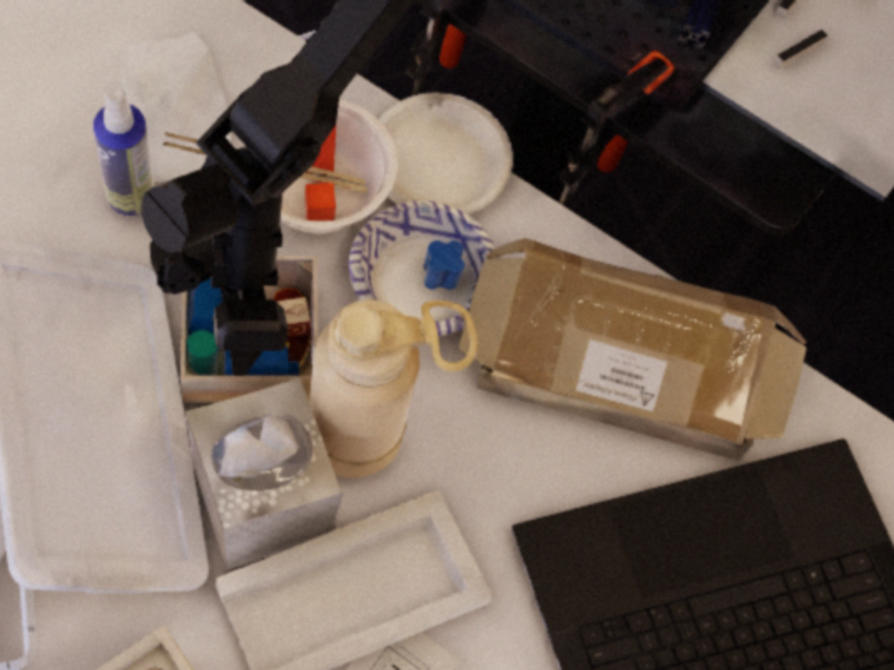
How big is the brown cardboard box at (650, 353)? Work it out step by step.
Actual size: about 31.6 cm
Edge pixels: (471, 304), (795, 393)
Apparent size = sqrt((795 - 471)^2 + (393 - 304)^2) = 336 px
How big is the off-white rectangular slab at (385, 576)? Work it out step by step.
Actual size: about 22.7 cm
Edge pixels: (237, 638), (466, 543)
Apparent size = sqrt((466 - 237)^2 + (638 - 543)^2) = 248 px
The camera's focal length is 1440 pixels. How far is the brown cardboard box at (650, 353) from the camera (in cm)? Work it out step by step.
Distance = focal length * actual size / apparent size = 1440 * 31.6 / 336 = 135.4 cm
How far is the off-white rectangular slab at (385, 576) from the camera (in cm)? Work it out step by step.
Distance = focal length * actual size / apparent size = 1440 * 22.7 / 248 = 131.8 cm
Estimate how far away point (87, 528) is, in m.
1.27
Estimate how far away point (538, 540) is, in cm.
134.6
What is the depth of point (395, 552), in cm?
134.0
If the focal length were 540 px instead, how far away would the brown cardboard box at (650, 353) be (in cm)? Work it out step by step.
Distance = focal length * actual size / apparent size = 540 * 31.6 / 336 = 50.8 cm
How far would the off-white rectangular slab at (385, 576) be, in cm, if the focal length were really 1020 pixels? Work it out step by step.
Distance = focal length * actual size / apparent size = 1020 * 22.7 / 248 = 93.4 cm
